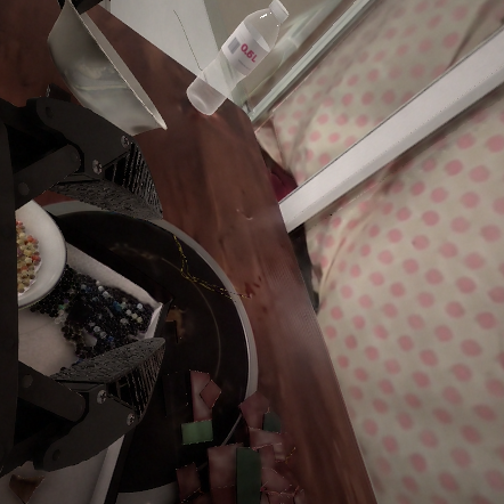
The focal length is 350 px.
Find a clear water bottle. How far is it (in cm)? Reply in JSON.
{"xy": [245, 45], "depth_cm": 59.2}
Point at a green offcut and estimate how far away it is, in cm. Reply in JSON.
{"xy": [243, 480], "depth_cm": 33.2}
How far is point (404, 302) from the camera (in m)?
0.61
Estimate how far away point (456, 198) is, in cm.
56.7
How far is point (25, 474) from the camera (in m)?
0.24
